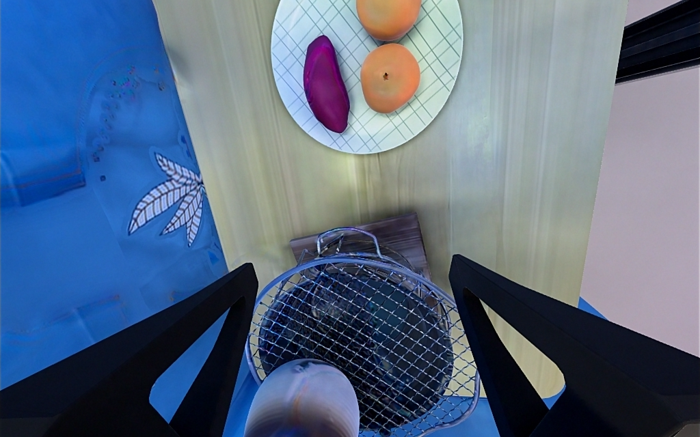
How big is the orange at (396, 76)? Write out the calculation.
True span ≈ 7.1 cm
Endpoints: (361, 84), (420, 72)
Apparent span = √((420 - 361)² + (84 - 72)²) = 60 px
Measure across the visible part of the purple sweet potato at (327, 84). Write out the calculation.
True span ≈ 5.1 cm
Endpoints: (304, 92), (343, 80)
Apparent span = √((343 - 304)² + (92 - 80)²) = 41 px
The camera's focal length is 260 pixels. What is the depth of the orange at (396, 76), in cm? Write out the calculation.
Depth = focal length · true span / apparent span = 260 · 7.1 / 60 = 30.8 cm
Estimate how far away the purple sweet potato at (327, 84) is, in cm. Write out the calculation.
Depth = focal length · true span / apparent span = 260 · 5.1 / 41 = 32.3 cm
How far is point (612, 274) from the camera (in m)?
1.115
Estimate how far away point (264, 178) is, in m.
0.422
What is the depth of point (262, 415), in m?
0.237
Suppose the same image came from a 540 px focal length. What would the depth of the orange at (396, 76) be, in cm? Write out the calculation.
Depth = focal length · true span / apparent span = 540 · 7.1 / 60 = 63.9 cm
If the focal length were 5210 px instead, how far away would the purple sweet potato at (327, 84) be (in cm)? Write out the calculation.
Depth = focal length · true span / apparent span = 5210 · 5.1 / 41 = 648.1 cm
